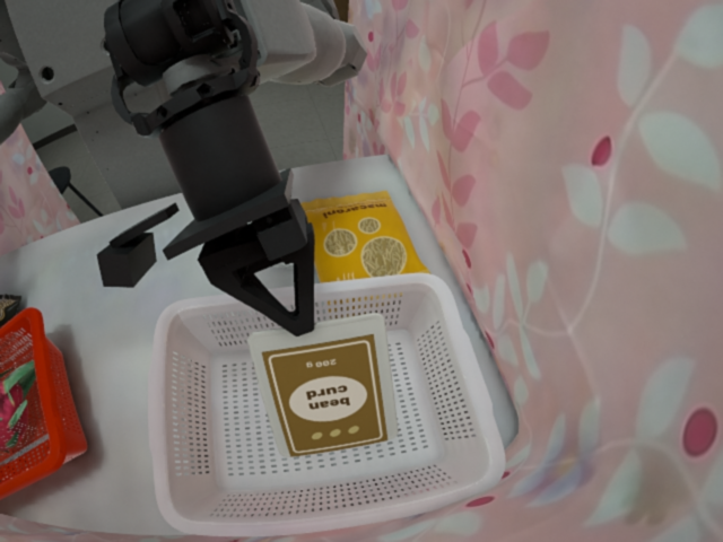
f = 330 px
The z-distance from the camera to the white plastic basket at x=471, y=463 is 29.8 centimetres.
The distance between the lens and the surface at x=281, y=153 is 181.7 centimetres.
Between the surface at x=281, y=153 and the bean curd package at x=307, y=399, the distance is 182.3 centimetres.
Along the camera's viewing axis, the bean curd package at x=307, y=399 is 23.1 centimetres out.
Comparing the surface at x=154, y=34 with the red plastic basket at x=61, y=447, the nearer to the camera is the surface at x=154, y=34.
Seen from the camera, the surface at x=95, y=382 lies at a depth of 37.2 centimetres.
